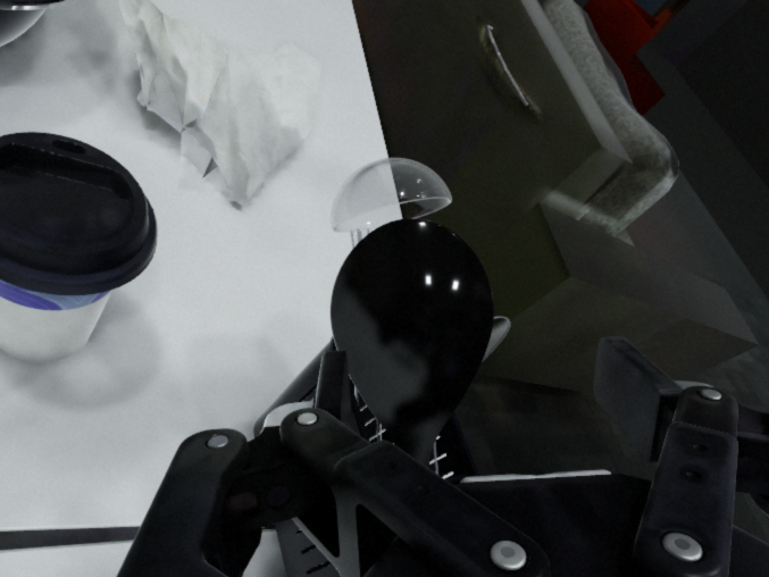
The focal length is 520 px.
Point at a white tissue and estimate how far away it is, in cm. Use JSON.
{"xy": [268, 94], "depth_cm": 50.8}
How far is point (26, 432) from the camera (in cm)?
25.8
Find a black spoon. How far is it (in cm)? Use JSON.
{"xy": [407, 285], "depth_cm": 17.0}
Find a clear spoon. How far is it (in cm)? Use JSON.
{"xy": [378, 206], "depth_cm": 20.3}
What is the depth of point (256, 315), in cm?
37.4
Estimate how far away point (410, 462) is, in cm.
9.4
